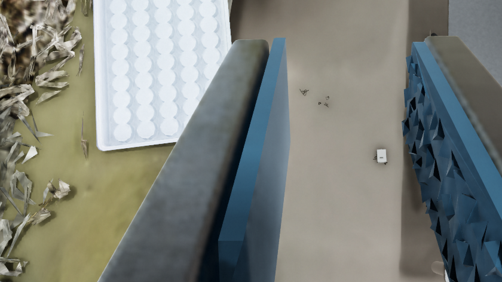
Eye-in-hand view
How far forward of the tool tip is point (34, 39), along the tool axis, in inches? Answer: 10.0
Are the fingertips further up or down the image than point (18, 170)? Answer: up
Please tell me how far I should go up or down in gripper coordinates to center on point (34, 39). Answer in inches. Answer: 2.9 down
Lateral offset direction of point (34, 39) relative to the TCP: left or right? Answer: left
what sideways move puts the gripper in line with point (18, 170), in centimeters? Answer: 20.8 to the left
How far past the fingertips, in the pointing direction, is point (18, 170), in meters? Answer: 0.207
